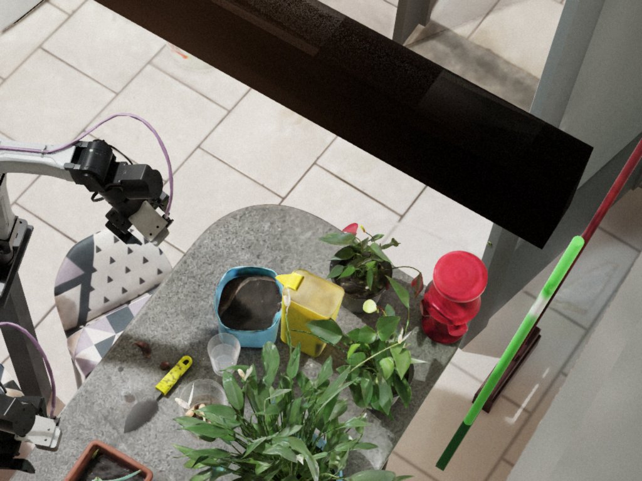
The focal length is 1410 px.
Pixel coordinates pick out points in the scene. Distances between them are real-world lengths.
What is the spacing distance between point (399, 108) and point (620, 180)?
6.696 ft

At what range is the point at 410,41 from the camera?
4461 mm

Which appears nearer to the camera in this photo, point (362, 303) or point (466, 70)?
point (362, 303)

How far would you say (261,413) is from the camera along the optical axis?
2654mm

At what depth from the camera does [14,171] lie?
2.731 metres

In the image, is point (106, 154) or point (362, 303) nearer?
point (106, 154)

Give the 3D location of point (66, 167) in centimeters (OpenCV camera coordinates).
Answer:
(-47.9, -13.8, 266.1)

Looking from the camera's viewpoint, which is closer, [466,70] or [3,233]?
[3,233]

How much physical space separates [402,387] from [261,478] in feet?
1.113

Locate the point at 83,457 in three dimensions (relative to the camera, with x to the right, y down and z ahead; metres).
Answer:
(-0.474, 0.434, 2.824)

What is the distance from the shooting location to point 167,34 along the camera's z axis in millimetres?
1229

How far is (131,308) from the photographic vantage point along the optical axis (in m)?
3.474

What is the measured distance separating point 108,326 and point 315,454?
879mm

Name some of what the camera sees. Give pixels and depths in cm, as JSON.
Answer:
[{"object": "red anthurium", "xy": [358, 260], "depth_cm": 304.4}, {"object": "peace lily", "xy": [311, 456], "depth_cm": 257.6}]

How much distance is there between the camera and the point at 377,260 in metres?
2.993

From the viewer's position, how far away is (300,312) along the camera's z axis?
115.51 inches

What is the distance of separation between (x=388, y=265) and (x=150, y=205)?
1.918 feet

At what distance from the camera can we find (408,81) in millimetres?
1121
